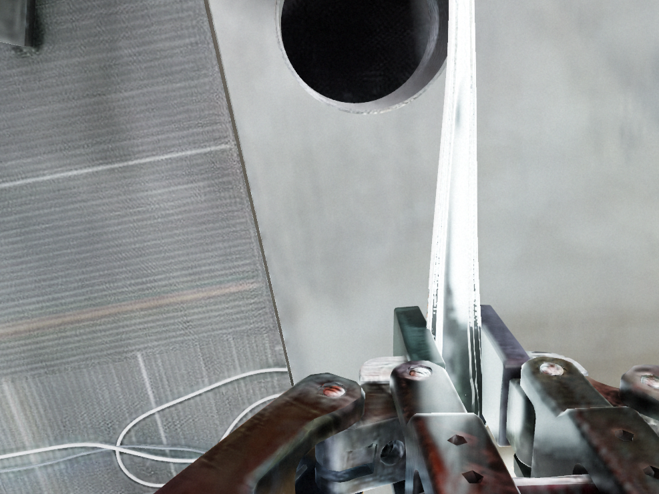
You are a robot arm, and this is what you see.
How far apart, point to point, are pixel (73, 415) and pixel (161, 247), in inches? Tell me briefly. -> Pixel (73, 415) and pixel (161, 247) sit about 15 in from each other.
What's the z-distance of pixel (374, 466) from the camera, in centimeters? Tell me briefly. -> The distance between the lens and pixel (374, 466) is 12 cm.
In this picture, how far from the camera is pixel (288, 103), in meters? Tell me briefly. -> The depth of pixel (288, 103) is 0.25 m.
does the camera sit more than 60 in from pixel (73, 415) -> No.
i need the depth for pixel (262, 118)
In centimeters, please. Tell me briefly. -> The range from the camera to pixel (262, 118) is 25 cm.
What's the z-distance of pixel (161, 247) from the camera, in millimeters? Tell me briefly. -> In camera coordinates, pixel (161, 247) has a depth of 1031 mm.
